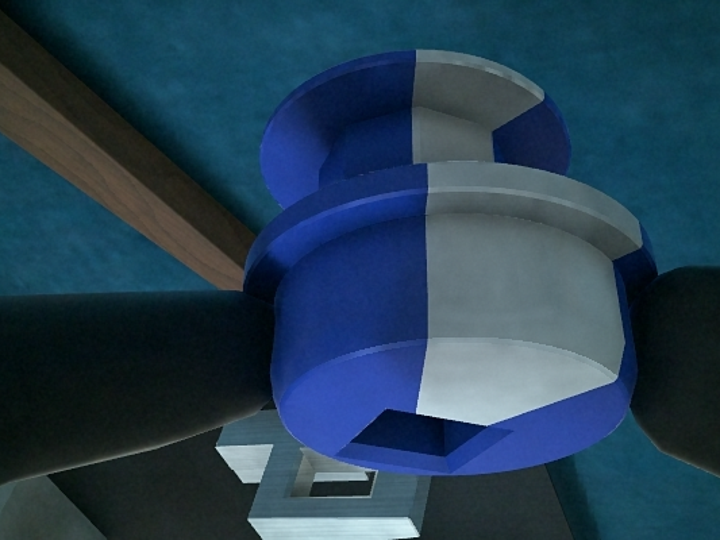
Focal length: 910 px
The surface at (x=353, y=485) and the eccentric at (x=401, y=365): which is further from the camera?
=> surface at (x=353, y=485)
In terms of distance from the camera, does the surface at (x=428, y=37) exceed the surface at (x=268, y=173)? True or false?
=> true
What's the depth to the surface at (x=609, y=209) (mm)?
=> 75
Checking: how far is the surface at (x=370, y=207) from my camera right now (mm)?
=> 73
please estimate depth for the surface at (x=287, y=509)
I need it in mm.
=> 182
